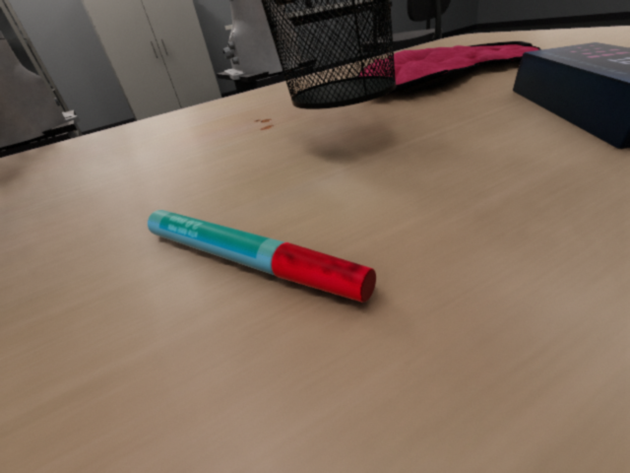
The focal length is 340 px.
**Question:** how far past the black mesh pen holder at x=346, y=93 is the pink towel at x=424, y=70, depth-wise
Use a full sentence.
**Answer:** The depth offset of the pink towel at x=424, y=70 relative to the black mesh pen holder at x=346, y=93 is 142 millimetres.

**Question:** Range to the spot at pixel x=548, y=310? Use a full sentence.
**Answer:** In camera coordinates, the spot at pixel x=548, y=310 has a depth of 118 millimetres.

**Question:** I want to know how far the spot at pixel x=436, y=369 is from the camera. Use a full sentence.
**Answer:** From where the picture was taken, the spot at pixel x=436, y=369 is about 107 millimetres away.

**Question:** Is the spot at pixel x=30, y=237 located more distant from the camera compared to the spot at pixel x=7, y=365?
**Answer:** Yes.

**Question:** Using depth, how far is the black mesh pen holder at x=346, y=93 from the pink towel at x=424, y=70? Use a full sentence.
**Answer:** The 3D distance between the black mesh pen holder at x=346, y=93 and the pink towel at x=424, y=70 comes to 196 millimetres.

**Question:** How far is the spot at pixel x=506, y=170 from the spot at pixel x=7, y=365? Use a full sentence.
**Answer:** A string stretched from the spot at pixel x=506, y=170 to the spot at pixel x=7, y=365 would measure 271 millimetres.

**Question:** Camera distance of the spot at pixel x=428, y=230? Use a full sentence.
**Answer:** From where the picture was taken, the spot at pixel x=428, y=230 is about 169 millimetres away.

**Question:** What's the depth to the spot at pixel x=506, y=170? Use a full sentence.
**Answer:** Seen from the camera, the spot at pixel x=506, y=170 lies at a depth of 206 millimetres.

